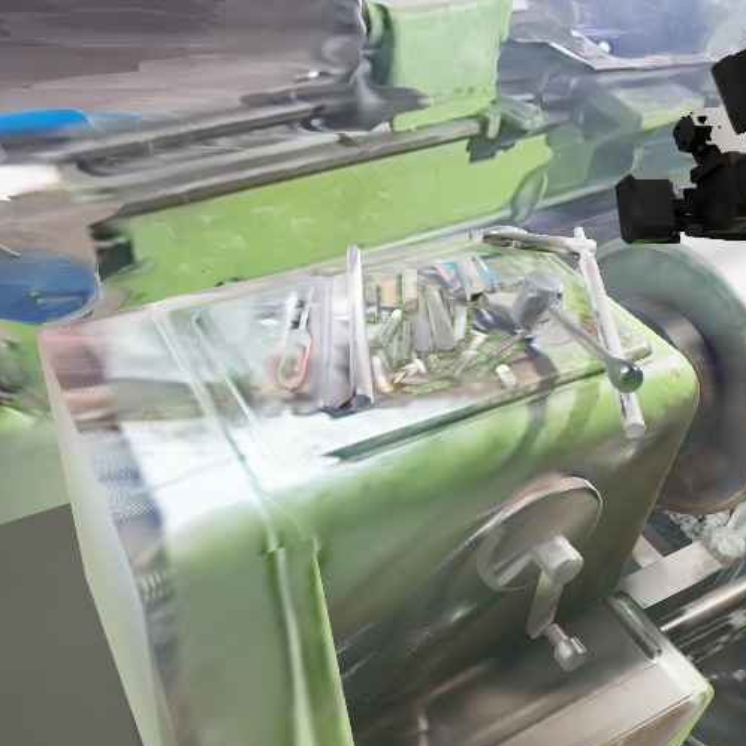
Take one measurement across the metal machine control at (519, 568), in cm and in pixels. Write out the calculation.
Physical size: about 10.8 cm
Edges: (477, 564), (576, 574)
Apparent size = sqrt((576 - 477)^2 + (574 - 564)^2) = 100 px
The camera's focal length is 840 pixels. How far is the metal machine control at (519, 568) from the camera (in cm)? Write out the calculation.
Depth = focal length * physical size / apparent size = 840 * 10.8 / 100 = 90.7 cm
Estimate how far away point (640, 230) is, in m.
0.755
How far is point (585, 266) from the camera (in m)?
1.039
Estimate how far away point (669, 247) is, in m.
1.082
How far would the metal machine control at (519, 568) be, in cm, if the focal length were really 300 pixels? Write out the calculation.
Depth = focal length * physical size / apparent size = 300 * 10.8 / 100 = 32.4 cm
